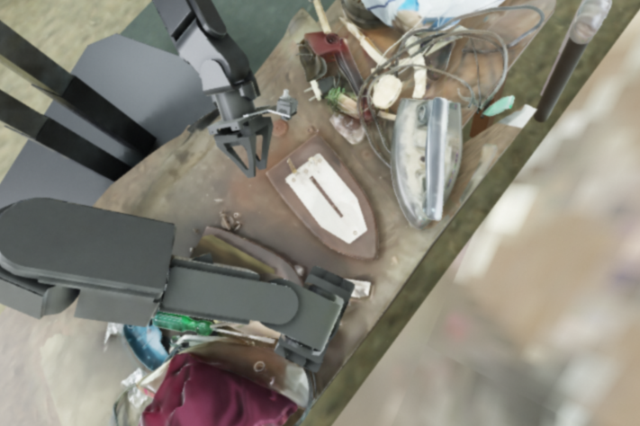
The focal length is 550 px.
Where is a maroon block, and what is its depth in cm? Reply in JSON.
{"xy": [320, 52], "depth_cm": 101.4}
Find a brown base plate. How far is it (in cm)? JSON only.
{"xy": [277, 264], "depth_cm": 93.6}
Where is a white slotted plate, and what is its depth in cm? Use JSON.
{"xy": [351, 218], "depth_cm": 94.2}
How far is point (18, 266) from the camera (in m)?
0.50
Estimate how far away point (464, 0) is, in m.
0.99
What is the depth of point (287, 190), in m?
0.98
